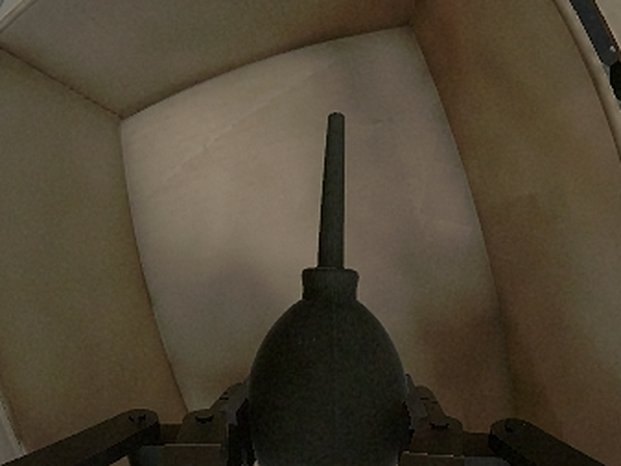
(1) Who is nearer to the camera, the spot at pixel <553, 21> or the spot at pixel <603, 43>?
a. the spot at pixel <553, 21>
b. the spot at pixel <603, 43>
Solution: a.
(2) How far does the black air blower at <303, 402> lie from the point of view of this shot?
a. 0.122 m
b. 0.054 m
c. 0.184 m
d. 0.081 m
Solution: d.
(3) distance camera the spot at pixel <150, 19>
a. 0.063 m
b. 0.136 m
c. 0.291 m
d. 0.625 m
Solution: b.
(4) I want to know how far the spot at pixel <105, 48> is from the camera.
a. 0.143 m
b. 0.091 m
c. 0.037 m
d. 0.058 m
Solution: a.
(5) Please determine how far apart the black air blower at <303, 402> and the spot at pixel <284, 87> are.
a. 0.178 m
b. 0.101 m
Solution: a.
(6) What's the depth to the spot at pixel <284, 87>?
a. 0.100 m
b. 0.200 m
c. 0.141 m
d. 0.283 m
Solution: b.
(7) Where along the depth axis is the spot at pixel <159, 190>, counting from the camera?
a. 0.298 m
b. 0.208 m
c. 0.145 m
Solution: b.
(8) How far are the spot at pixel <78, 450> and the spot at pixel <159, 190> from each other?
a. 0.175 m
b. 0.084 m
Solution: a.
